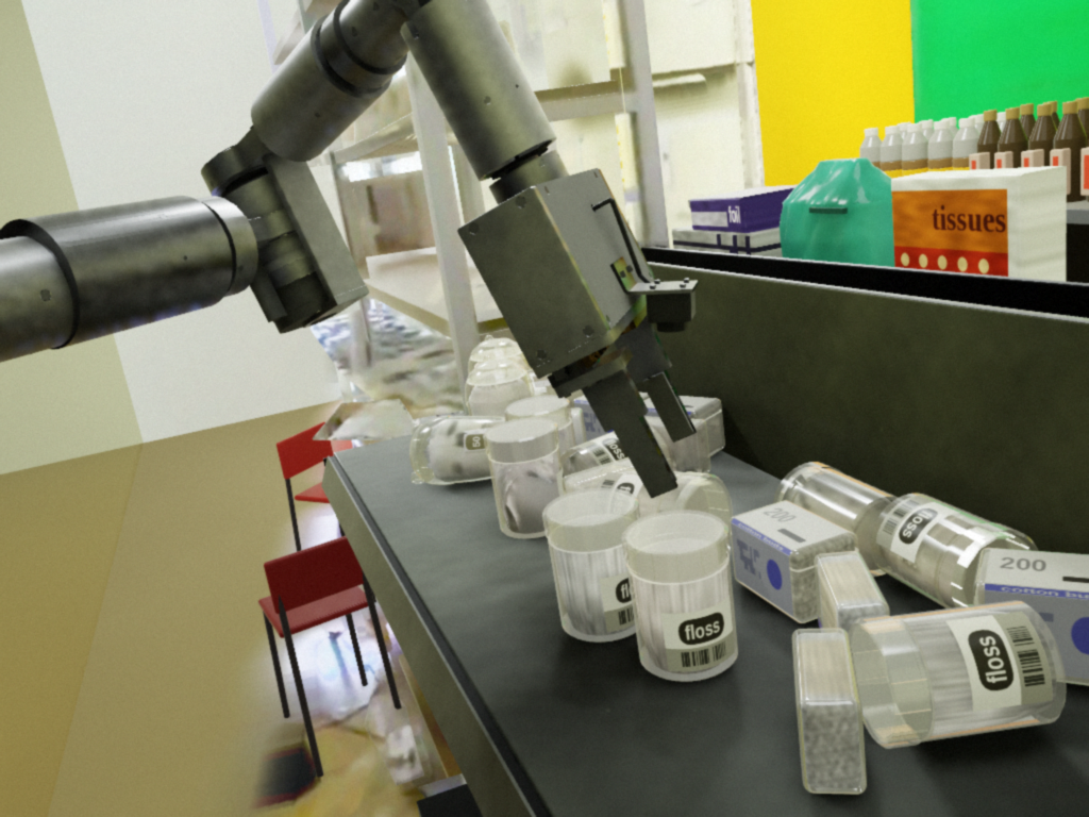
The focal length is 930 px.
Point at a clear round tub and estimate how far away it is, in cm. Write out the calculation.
Pixel: (671, 618)
Edges: (636, 628), (734, 619)
Span in pixels = sqrt((734 - 636)^2 + (628 - 619)^2) = 98 px
True span: about 5.8 cm
Depth = focal length * true span / span in pixels = 930 * 5.8 / 98 = 55.0 cm
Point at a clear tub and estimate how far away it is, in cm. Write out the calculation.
Pixel: (911, 545)
Edges: (898, 580), (944, 502)
Span in pixels = sqrt((944 - 898)^2 + (580 - 502)^2) = 91 px
True span: about 5.8 cm
Depth = focal length * true span / span in pixels = 930 * 5.8 / 91 = 59.3 cm
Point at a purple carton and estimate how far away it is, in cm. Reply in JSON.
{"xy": [713, 217], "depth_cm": 105.4}
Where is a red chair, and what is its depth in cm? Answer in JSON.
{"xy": [305, 574], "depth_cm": 232.3}
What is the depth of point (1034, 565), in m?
0.506
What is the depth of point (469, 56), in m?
0.475
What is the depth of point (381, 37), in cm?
56.4
